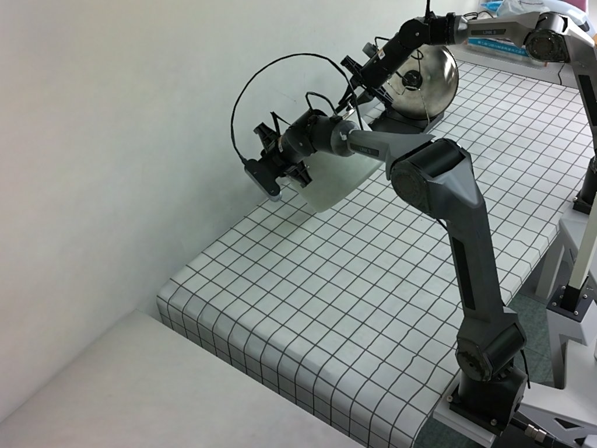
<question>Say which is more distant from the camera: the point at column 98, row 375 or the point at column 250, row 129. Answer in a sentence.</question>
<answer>The point at column 250, row 129 lies farther out.</answer>
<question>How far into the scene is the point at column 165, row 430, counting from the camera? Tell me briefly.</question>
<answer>About 1.01 metres from the camera.</answer>
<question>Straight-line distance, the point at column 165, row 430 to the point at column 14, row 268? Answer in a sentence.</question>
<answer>The distance is about 0.35 metres.</answer>
